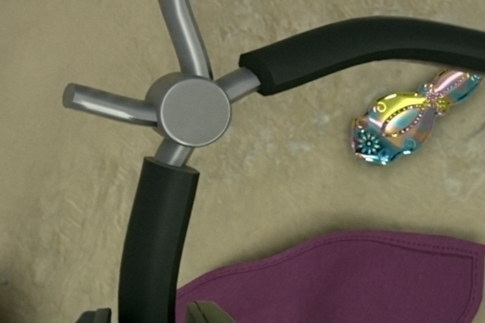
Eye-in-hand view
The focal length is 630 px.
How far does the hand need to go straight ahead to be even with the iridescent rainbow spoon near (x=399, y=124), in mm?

about 124 millimeters

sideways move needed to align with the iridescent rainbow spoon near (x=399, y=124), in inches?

right: 3.8 inches

